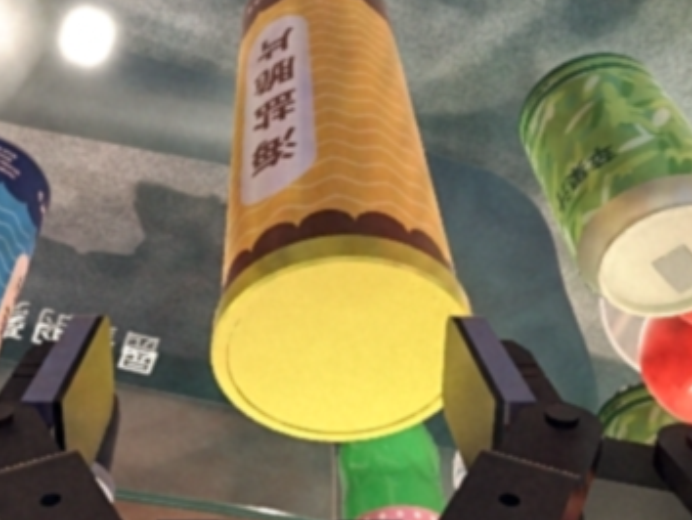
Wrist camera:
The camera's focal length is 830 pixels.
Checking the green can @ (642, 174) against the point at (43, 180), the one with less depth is the green can @ (642, 174).
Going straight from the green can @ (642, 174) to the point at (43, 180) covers 27.9 cm.
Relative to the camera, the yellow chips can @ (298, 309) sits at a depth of 21.1 cm.
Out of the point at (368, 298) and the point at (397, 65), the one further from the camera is the point at (397, 65).
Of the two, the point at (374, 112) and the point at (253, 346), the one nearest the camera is the point at (253, 346).
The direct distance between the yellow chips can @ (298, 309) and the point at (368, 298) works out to 1.8 cm.
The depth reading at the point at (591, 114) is 35.3 cm.
